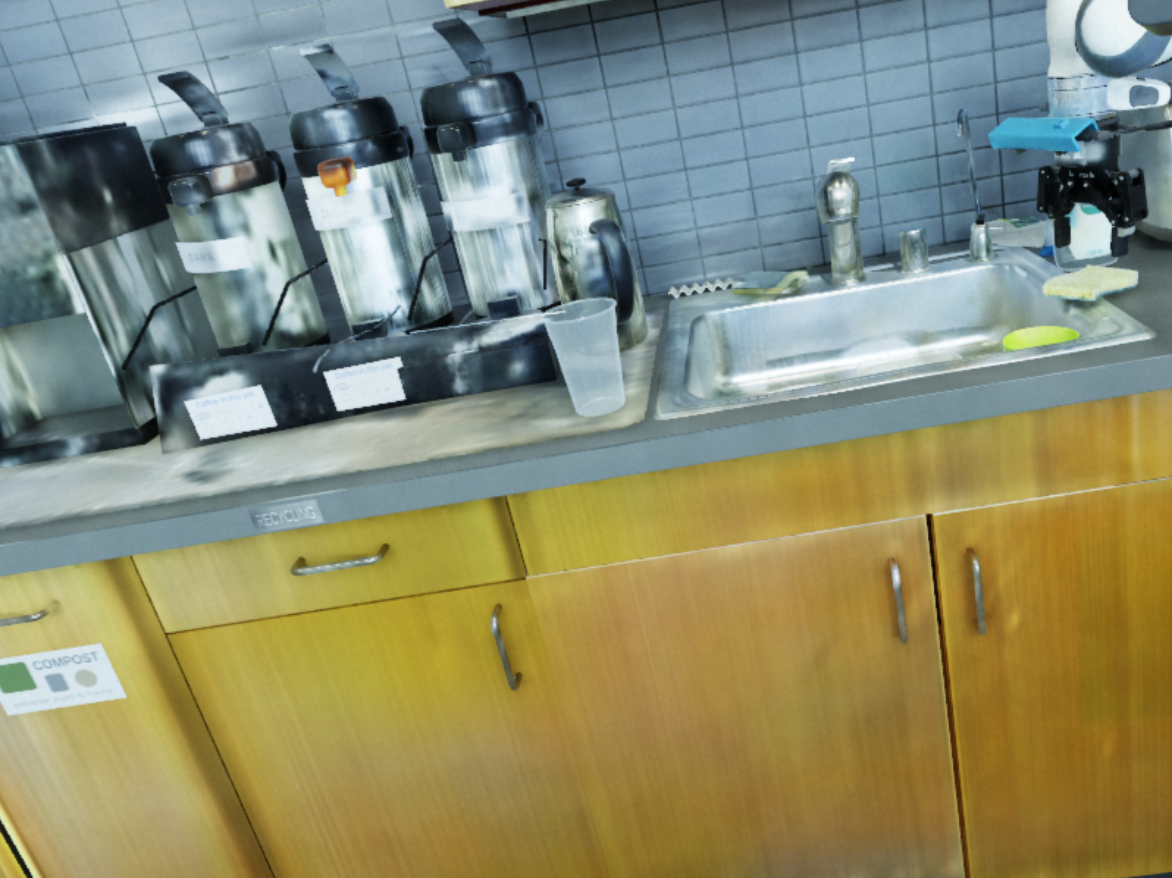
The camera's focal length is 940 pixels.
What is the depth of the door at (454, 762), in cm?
121.3
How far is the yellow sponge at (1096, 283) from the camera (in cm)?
111.7
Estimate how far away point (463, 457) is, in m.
1.04
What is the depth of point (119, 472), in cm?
118.8
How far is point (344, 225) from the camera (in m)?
1.27
